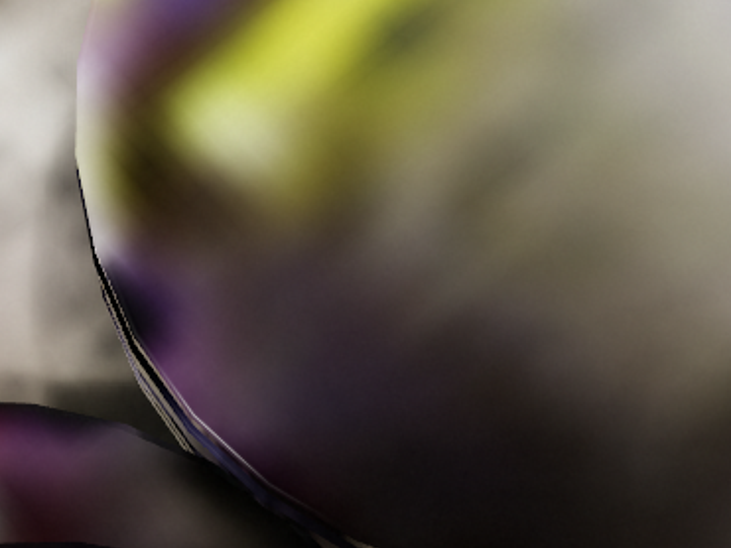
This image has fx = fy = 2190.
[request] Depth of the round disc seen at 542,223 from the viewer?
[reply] 3.4 in
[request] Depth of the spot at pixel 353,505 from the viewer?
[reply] 3.2 in
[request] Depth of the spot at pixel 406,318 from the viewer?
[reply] 3.3 in
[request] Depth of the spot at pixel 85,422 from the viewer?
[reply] 3.4 in
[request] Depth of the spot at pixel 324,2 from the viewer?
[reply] 3.5 in
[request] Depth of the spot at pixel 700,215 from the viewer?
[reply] 3.4 in
